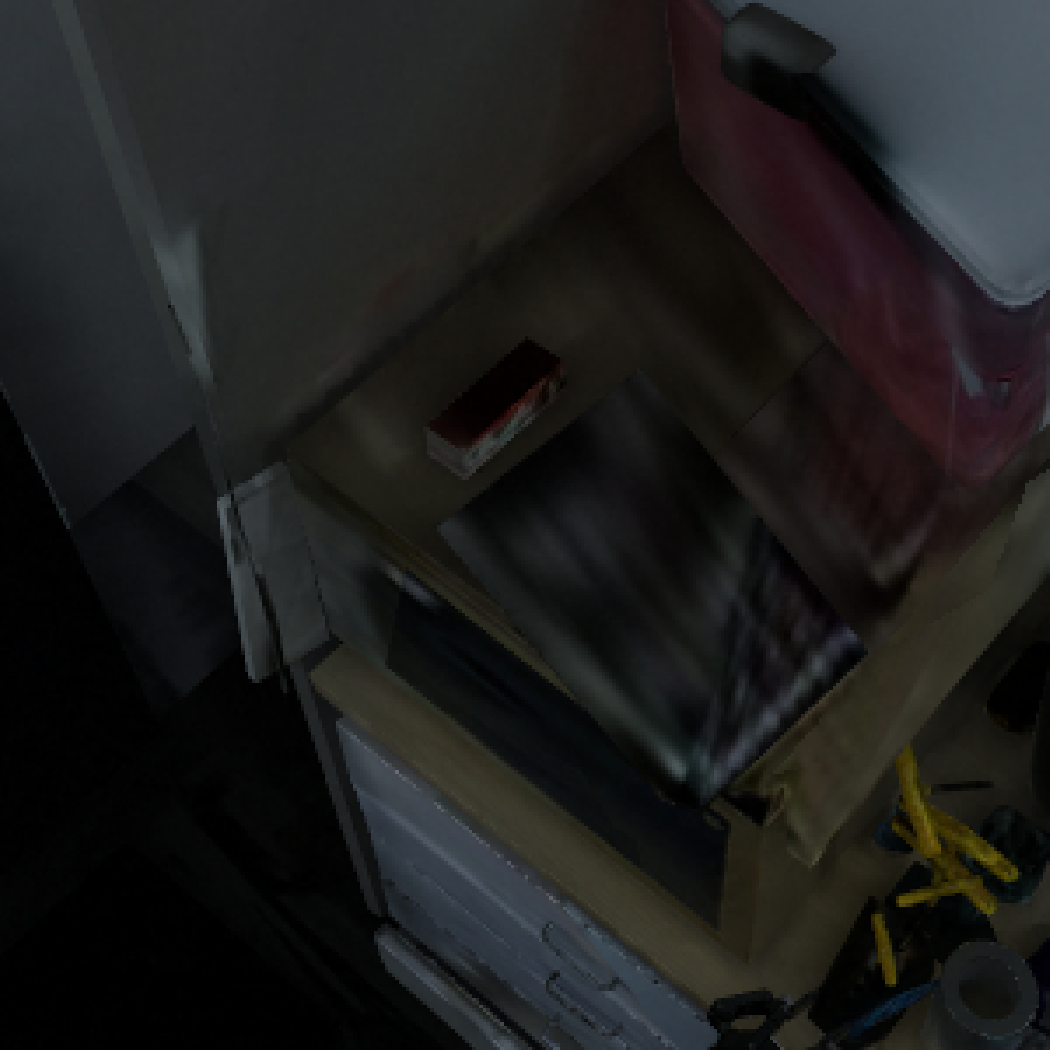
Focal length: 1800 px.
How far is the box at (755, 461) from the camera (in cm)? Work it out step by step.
Actual size ≈ 67.7 cm
Opposite edges: (514, 255), (1000, 670)
Size in pixels = √((1000 − 514)² + (670 − 255)²) = 639 px
Distance = focal length × actual size ÷ size in pixels = 1800 × 67.7 ÷ 639 = 190.7 cm
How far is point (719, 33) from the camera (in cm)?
174.8
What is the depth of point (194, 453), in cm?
326.8
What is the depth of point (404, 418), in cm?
180.1
